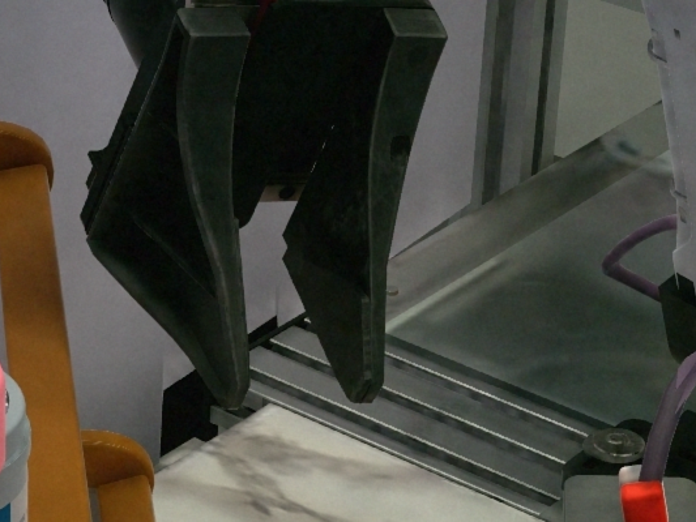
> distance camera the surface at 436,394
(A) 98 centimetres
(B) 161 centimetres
B
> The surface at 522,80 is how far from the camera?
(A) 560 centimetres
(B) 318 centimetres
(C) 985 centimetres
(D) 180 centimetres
D
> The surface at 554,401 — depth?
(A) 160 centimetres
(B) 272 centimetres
A
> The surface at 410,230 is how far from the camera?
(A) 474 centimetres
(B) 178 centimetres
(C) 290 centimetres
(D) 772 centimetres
B
